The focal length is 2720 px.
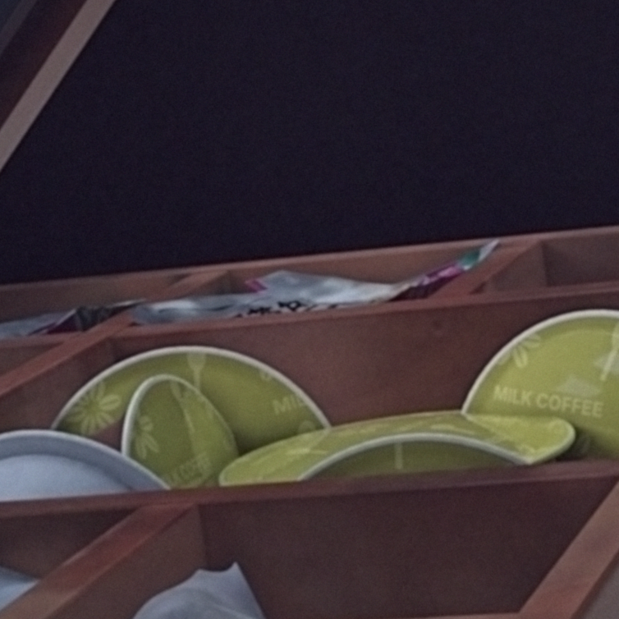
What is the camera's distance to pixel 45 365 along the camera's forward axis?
1.499 ft

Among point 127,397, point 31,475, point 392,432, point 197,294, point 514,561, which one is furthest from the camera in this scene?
point 197,294

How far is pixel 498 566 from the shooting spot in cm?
32.8

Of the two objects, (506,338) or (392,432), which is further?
(506,338)

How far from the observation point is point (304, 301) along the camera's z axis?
50.8 centimetres

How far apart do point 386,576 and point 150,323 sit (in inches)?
6.28

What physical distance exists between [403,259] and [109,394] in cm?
10.2

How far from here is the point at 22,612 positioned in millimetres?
297

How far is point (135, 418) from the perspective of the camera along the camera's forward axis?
0.402m

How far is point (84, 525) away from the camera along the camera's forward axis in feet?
1.129

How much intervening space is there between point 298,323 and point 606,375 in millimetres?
71

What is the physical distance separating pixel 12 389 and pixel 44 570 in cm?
9.6

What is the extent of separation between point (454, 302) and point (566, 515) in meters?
0.138

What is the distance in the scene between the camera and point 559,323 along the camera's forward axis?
0.421m

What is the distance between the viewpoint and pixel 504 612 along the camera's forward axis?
0.329 metres

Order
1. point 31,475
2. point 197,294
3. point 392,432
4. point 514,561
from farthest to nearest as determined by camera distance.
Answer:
point 197,294
point 392,432
point 31,475
point 514,561

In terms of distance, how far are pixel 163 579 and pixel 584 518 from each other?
51 mm

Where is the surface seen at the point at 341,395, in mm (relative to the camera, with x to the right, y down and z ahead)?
(5, 15, 468)

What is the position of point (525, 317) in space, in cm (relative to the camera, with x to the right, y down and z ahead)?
(3.6, 0.1, 45.5)

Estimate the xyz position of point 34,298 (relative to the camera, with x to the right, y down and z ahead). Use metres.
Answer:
(-0.056, -0.002, 0.552)

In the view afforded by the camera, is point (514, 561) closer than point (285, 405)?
Yes

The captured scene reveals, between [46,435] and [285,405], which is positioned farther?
[285,405]

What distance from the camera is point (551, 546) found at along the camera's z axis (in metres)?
0.326
